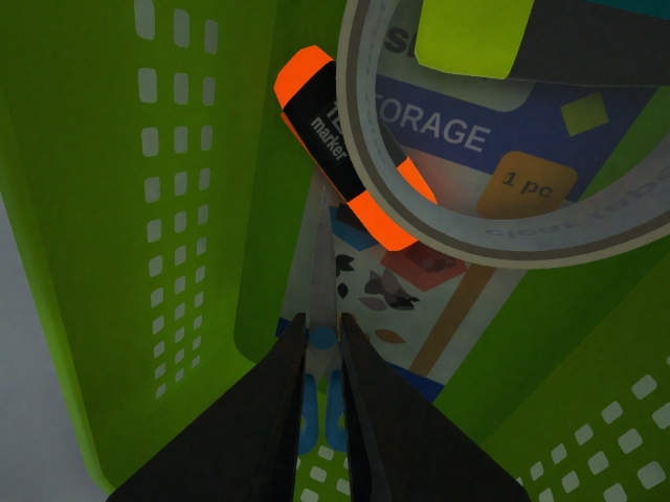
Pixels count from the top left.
For this image, determine the depth of the point at <278, 2>. No need to be exact. The camera is 10 cm from the point at <278, 2>.
What's the depth to the point at <657, 305>? No need to be exact. Approximately 9 cm.
does the camera sit more than 10 cm from the point at <221, 322> yes
How far does the camera sit from the point at <464, 282>? No need to be exact. Depth: 12 cm.
Given 7.2 cm, is the point at <290, 72> nearer the camera than that? no
Could you work out the distance between the point at <657, 305> and the point at <566, 501>? No need to be exact. Best guess: 7 cm.
